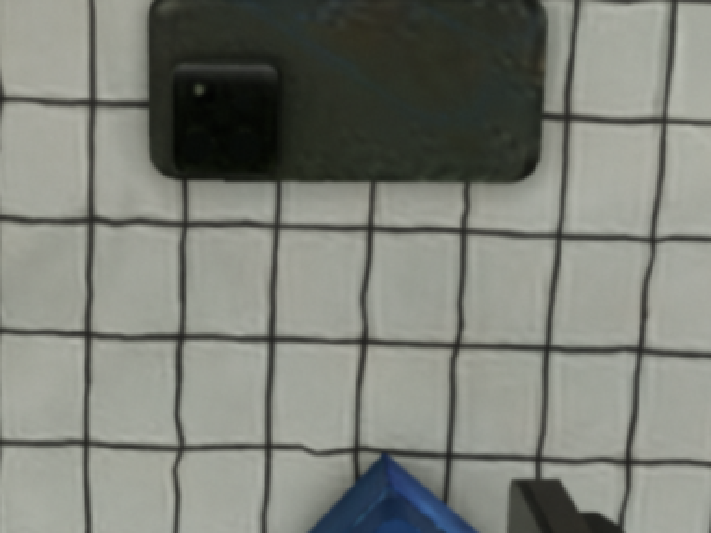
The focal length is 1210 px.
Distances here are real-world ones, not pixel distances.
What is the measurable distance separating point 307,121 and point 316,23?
0.038 metres

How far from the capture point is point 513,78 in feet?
1.556

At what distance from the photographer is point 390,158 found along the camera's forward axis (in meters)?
0.478

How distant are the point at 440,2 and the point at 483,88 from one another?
0.037m

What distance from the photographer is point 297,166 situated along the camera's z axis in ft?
1.562

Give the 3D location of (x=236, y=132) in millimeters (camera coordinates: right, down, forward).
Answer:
(-46, -52, 469)

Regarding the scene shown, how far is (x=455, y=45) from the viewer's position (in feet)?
1.544

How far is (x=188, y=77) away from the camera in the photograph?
46.3 cm

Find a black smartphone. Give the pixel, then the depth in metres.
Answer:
(312, 108), 0.472 metres

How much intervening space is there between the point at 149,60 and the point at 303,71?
0.060 meters

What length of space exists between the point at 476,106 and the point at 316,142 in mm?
64

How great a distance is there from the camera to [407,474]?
19.97 inches

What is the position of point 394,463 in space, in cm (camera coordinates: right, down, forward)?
(1.6, 8.2, 50.6)

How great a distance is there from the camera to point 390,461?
50.4cm

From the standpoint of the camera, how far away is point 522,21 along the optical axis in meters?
0.470
